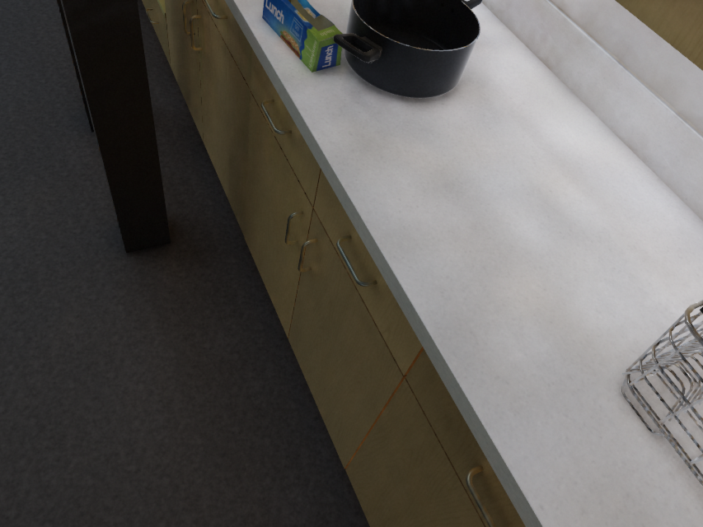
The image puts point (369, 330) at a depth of 93.5 centimeters.
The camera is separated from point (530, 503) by 57.8 centimeters.
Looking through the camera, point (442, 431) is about 78.4 centimeters away.
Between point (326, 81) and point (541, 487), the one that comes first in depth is point (541, 487).
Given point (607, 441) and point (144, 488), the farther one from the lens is point (144, 488).
